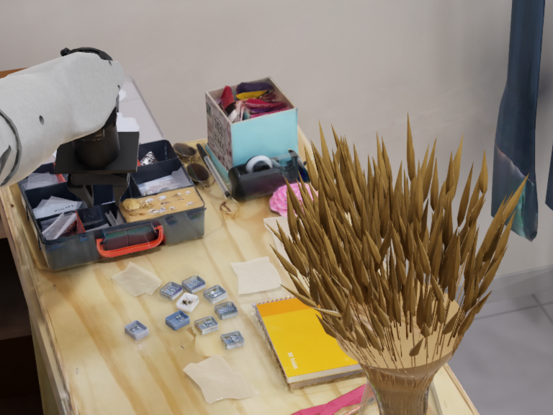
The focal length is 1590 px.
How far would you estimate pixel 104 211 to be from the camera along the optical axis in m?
2.081

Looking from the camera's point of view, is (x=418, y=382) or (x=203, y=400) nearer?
(x=418, y=382)

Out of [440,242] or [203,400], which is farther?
[203,400]

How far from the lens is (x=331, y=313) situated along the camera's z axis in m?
1.366

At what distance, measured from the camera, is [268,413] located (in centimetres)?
181.1

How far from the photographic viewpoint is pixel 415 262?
4.993 ft

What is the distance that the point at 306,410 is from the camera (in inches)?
71.27

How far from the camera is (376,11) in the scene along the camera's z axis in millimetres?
2986

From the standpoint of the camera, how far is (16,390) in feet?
10.407

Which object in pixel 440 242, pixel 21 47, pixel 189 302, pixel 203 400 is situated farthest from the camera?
pixel 21 47

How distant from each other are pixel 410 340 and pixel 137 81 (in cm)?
150.0

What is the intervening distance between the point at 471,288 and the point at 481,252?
33mm

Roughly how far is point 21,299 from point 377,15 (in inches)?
33.57

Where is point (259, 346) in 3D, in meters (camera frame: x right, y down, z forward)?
(-0.020, 0.167, 1.908)

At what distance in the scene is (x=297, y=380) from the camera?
1.833 meters

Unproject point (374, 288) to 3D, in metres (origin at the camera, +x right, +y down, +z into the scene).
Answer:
(0.090, 0.074, 1.460)

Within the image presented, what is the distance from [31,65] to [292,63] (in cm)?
49.6
